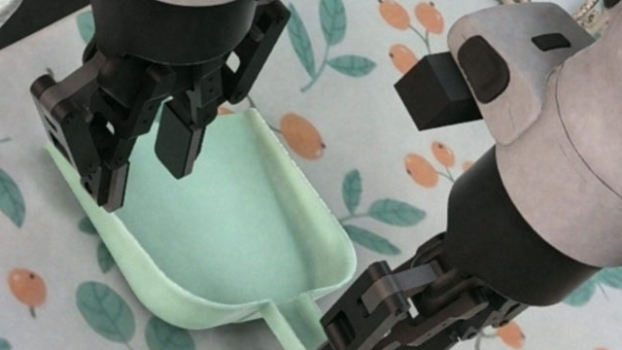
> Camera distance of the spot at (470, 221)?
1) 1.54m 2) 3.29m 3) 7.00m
1
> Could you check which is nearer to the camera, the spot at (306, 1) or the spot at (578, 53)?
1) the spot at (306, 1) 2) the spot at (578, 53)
2
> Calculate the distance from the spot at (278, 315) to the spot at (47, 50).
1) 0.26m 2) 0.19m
2
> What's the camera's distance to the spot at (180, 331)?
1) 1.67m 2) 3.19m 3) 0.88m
1
